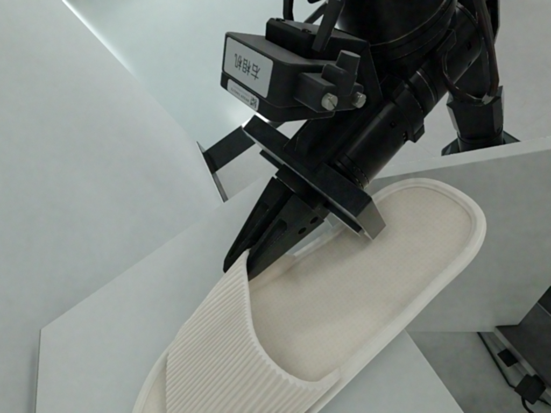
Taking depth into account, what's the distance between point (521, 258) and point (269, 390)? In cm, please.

41.0 cm

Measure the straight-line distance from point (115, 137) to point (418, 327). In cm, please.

91.0 cm

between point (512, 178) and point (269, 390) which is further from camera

point (512, 178)

